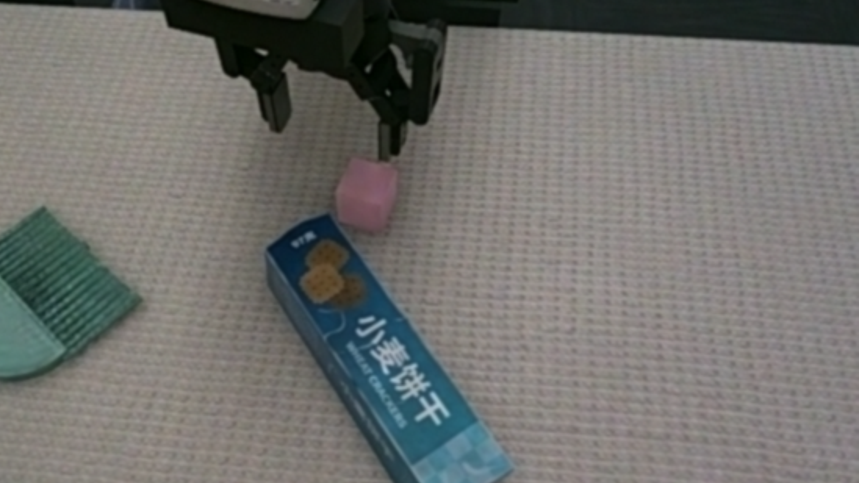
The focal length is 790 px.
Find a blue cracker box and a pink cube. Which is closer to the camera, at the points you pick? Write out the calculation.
Blue cracker box: pixel (424, 441), depth ≈ 45.7 cm
Pink cube: pixel (373, 202), depth ≈ 56.2 cm
Comparison: 45.7 < 56.2
Closer: blue cracker box
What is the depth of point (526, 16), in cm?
177.8
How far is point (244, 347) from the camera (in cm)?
53.9
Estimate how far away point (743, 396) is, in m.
0.513
